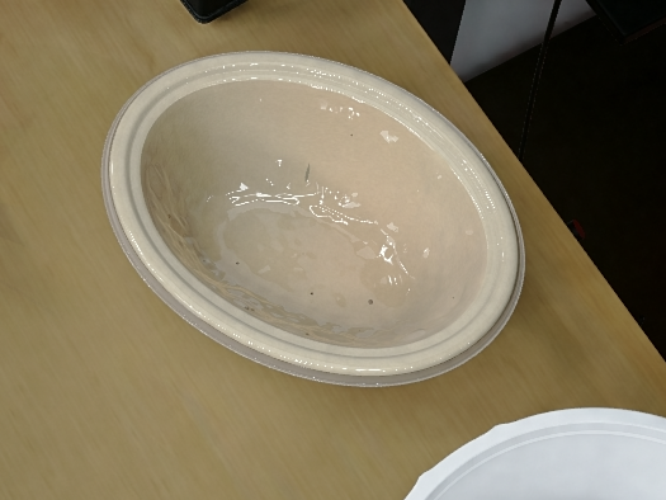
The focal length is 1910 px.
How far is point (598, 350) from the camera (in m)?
1.010
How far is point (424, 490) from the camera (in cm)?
87.5
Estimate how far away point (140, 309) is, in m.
1.006
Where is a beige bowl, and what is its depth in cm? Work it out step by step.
Location: (268, 206)
Endpoints: (115, 118), (509, 315)
Span in the image = sqrt((509 - 115)^2 + (315 - 118)^2) = 441 px
True span ≈ 22.3 cm
Depth = focal length * true span / span in the image = 1910 * 22.3 / 441 = 96.6 cm
